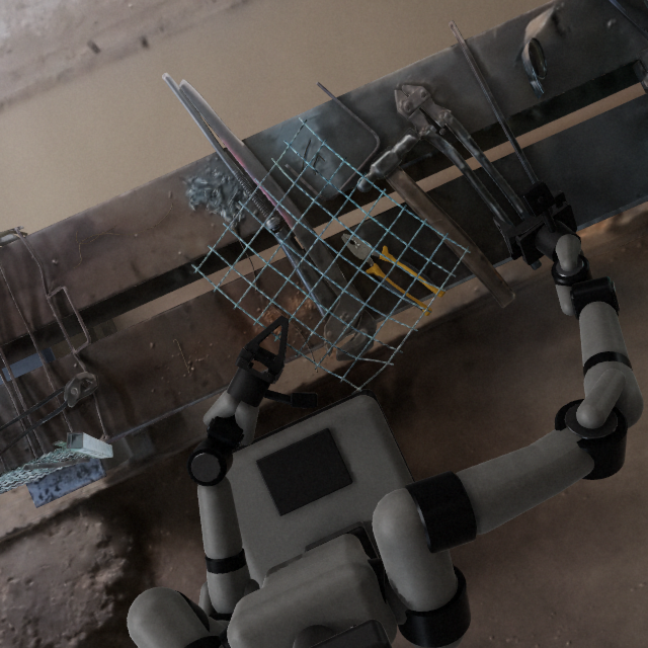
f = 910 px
> Out of the wire cage at (94, 451) and the straight metal rod at (514, 141), which one is the farther away? Answer in a sentence.
The straight metal rod is further away.
> What's the depth to the wooden handled hammer at (476, 263)? Tell me briefly.
Estimated at 5.1 ft.
> Camera distance of the rolled metal band at (538, 54)? Answer in a sentence.
The depth is 5.1 ft.
> Tell me the distance between the straight metal rod at (514, 141) and the wooden handled hammer at (476, 263). Tell me briefly.
Approximately 0.7 ft.
> How far away from the viewer does the bolt cutters at (418, 98) sit? Answer in a sentence.
I'd estimate 5.1 ft.
> Work out how far the bolt cutters at (418, 98) is from the rolled metal band at (538, 54). Tell me briefly.
Somewhere around 0.7 ft.
